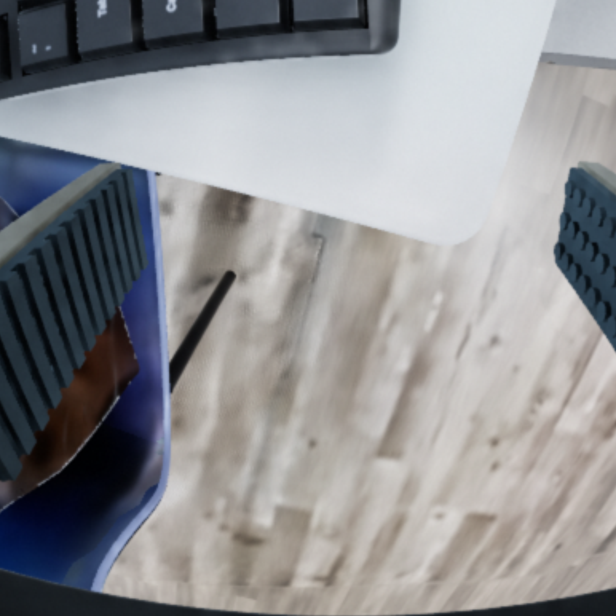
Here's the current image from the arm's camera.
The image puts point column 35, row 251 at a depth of 5.9 cm.
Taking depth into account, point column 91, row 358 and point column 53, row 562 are 27.1 cm apart.
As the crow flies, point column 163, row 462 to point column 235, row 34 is 63.4 cm.
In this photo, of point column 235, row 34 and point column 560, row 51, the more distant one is point column 560, row 51.
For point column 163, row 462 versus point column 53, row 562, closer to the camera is point column 53, row 562.
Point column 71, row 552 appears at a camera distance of 55.2 cm.
